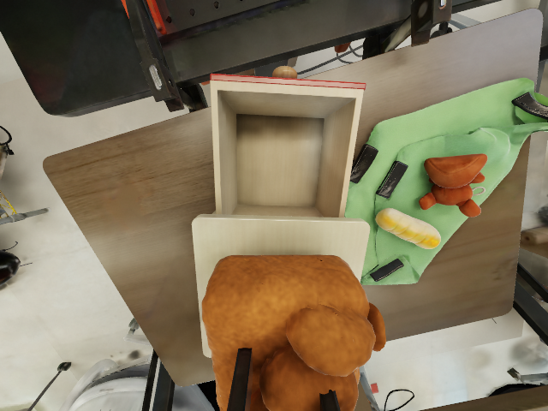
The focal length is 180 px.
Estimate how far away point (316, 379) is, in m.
0.081
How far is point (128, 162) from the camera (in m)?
0.239
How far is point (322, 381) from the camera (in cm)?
8.1
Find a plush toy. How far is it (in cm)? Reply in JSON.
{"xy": [451, 187], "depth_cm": 22.0}
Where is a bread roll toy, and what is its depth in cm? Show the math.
Location: (413, 227)
Edge pixels: (376, 214), (440, 242)
Apparent size = sqrt((440 - 376)**2 + (242 - 214)**2) = 70 px
True size ~ 9.5 cm
Distance from the camera = focal length * true size / apparent size = 180 * 9.5 / 70 = 24.4 cm
